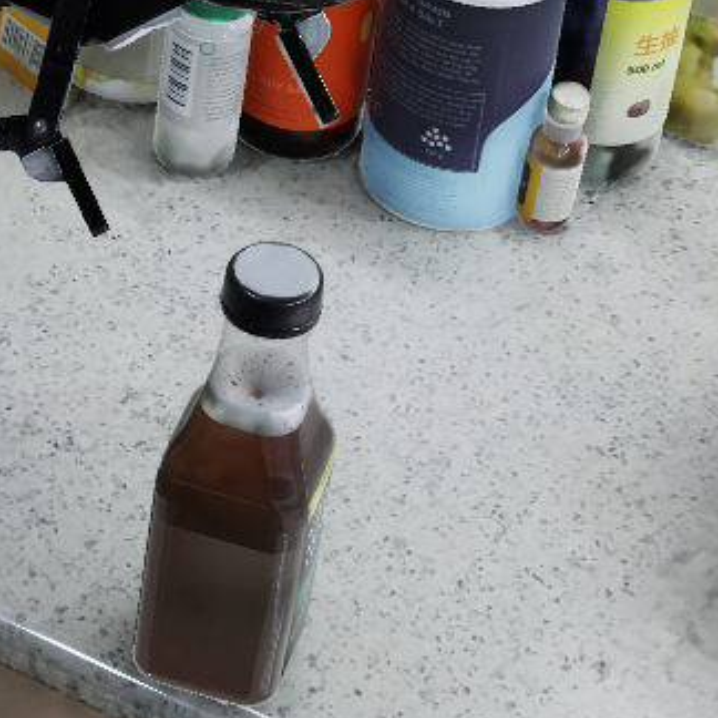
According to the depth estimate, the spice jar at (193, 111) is 2.1 m from the camera.
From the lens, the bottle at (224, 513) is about 1.8 m away.
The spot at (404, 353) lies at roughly 2.1 m from the camera.
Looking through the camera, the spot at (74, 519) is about 2.0 m away.
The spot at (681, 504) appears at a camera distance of 2.0 m.
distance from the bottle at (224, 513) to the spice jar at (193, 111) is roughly 0.3 m
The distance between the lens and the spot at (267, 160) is 2.2 m.
